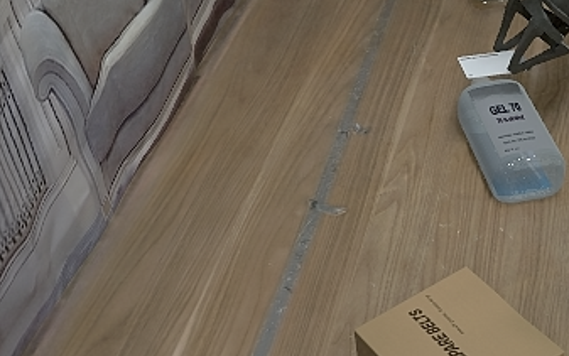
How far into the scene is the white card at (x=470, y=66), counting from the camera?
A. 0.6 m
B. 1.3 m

B

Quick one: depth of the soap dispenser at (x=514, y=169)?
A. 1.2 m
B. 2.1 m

A

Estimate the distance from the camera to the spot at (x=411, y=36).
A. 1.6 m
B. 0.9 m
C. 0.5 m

A

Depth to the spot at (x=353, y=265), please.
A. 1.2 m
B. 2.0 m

A

